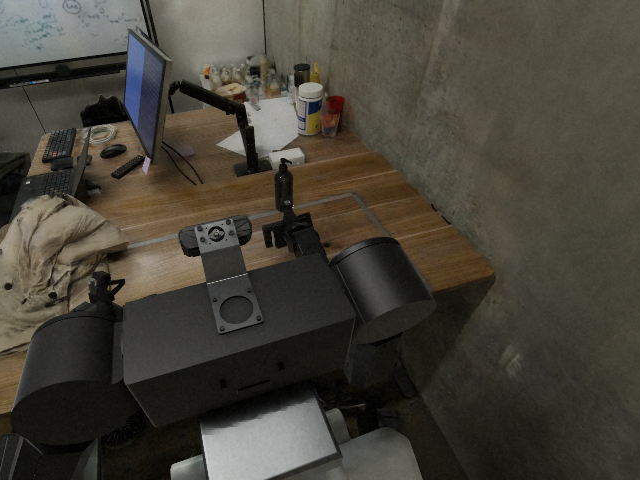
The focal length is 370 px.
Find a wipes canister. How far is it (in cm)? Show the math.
Position in the image: (305, 114)
Endpoints: (309, 134), (311, 82)
Size in the image = sqrt((311 - 309)**2 + (134 - 82)**2) = 52 px
Physical size ~ 23.1 cm
Distance = focal length * physical size / size in the image = 370 * 23.1 / 52 = 164.4 cm
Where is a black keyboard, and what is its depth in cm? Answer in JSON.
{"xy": [63, 141], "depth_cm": 179.0}
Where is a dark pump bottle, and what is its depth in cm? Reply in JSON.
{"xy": [281, 180], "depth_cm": 122.5}
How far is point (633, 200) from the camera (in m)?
0.716
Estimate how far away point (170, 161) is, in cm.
166.6
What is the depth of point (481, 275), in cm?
107.9
